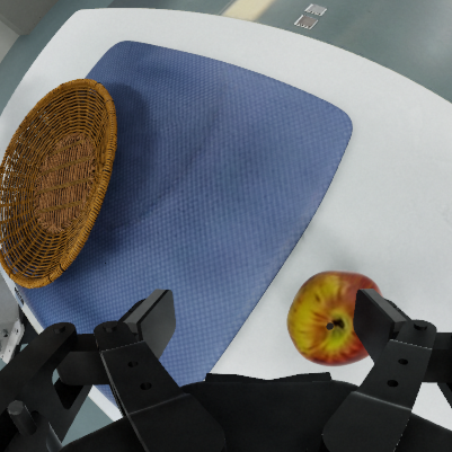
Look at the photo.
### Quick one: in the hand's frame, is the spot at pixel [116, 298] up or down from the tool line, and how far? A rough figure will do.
6 cm down

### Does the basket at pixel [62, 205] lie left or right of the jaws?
Left

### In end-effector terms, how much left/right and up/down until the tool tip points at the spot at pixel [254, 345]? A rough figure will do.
1 cm left, 9 cm down

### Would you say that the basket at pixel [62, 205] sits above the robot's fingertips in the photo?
Yes

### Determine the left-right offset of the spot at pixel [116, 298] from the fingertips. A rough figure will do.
16 cm left

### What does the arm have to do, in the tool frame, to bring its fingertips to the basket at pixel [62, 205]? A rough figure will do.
27 cm left, 4 cm up, 18 cm forward

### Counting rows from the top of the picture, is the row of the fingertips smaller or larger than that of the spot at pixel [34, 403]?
Smaller

